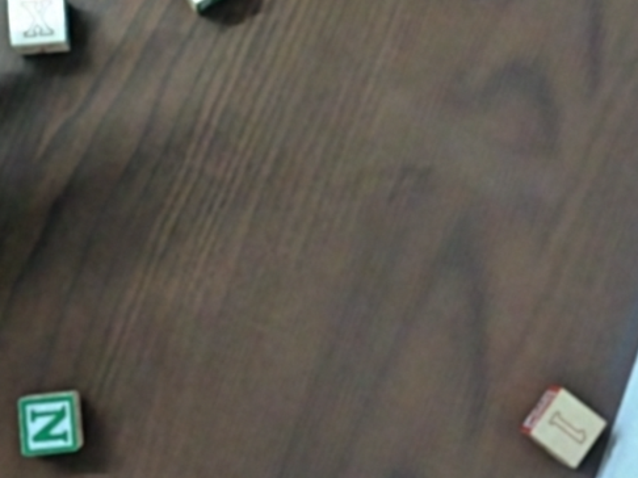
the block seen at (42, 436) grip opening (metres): 0.033
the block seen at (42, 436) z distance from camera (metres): 0.819
